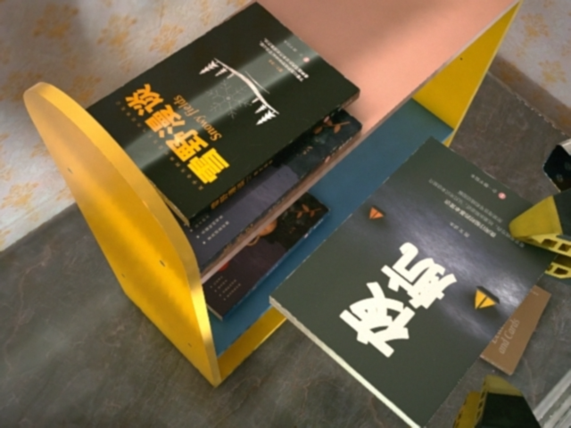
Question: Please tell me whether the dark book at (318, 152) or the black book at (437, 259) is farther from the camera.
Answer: dark book

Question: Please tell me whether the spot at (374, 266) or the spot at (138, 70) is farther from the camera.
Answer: spot at (138, 70)

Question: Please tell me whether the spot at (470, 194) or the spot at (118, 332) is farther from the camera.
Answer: spot at (118, 332)

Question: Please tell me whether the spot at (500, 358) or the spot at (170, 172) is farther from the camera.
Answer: spot at (500, 358)

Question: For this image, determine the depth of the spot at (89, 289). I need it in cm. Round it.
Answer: 93

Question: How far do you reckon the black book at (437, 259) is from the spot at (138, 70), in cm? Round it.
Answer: 57

